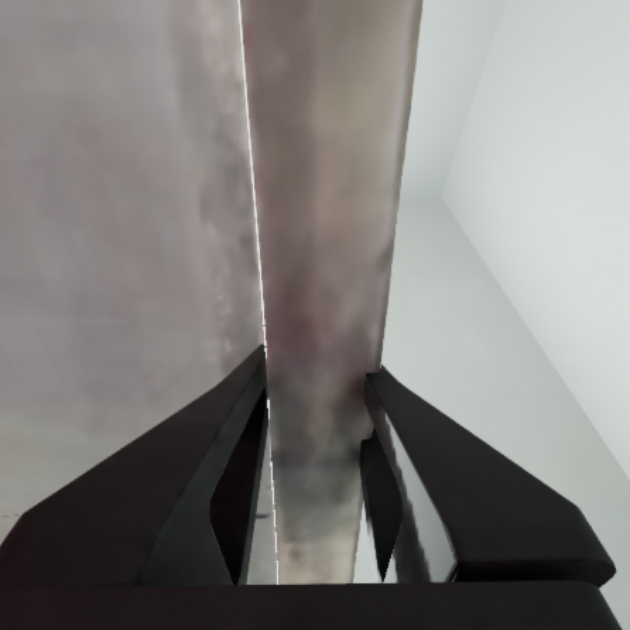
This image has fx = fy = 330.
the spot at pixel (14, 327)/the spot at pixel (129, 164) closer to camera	The spot at pixel (129, 164).
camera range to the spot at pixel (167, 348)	12.9 cm.
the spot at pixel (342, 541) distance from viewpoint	12.0 cm.
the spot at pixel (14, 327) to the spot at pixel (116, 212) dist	6.4 cm.
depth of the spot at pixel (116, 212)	10.5 cm.
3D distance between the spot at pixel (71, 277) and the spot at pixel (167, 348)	4.0 cm.
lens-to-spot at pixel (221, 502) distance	8.8 cm.
